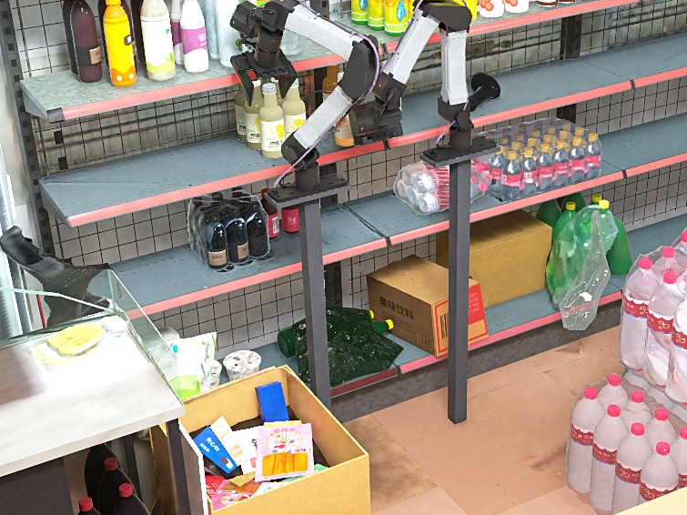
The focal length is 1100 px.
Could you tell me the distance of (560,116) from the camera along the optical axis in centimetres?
375.3

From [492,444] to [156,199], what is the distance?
4.112ft

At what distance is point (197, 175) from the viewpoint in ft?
9.54

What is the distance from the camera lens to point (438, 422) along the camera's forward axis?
3386 millimetres

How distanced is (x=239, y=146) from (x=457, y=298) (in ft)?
2.48

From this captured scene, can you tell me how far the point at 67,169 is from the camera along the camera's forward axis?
2.99 metres

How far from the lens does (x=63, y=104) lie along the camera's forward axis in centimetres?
262.3

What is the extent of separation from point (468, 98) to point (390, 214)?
0.58 meters

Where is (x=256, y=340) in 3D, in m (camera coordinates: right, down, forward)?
(-0.285, 0.272, 3.595)

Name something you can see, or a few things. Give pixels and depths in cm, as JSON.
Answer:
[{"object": "blue box", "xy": [277, 412], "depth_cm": 295.1}, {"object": "green bottle pack", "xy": [575, 287], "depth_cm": 358.4}, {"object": "lemon juice bottle", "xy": [269, 131], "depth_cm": 294.1}, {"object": "shrink wrapped bottle pack", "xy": [667, 287], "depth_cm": 282.4}]

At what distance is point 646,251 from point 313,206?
1.66 meters

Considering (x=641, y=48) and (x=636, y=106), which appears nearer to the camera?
(x=641, y=48)

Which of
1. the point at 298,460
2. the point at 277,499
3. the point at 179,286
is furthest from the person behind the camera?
the point at 179,286

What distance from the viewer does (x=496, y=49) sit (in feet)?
11.75

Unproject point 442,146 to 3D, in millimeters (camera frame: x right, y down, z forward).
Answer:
(265, -298, 2945)

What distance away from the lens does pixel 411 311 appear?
3.42 metres

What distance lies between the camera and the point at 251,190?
3.29m

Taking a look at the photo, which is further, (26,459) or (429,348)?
(429,348)
